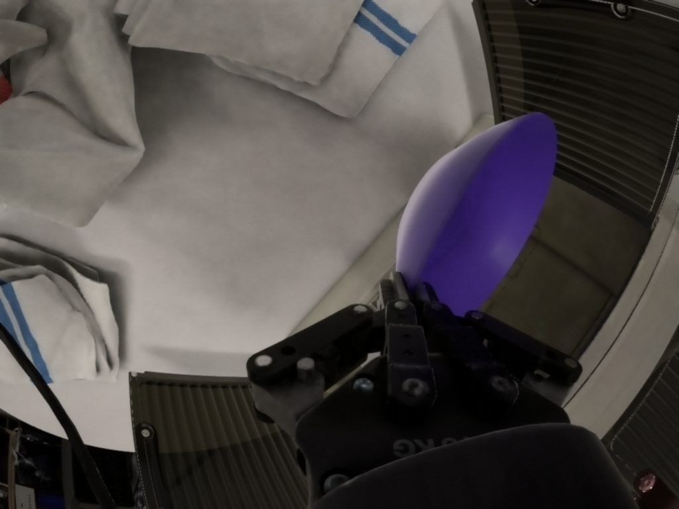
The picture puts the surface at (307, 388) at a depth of 3.3 inches.
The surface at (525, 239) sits 10.3 inches from the camera.
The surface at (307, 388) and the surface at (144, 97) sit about 8.5 inches from each other.
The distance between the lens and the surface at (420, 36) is 9.1 inches.
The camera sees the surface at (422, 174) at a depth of 13.1 inches.
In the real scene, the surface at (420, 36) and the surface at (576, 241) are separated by 14.9 inches, point to point.
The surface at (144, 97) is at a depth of 6.2 inches.
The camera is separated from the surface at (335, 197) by 11.4 inches.
